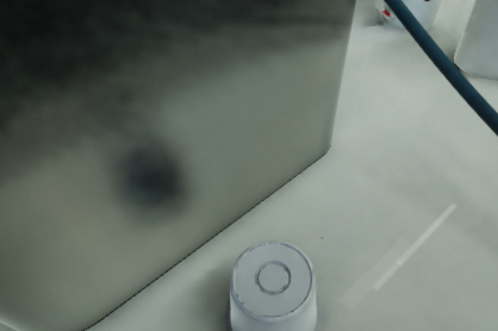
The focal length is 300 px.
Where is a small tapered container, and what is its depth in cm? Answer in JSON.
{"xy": [267, 289], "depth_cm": 12.6}
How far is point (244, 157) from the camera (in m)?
0.169
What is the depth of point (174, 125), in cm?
12.3
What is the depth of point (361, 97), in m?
0.307
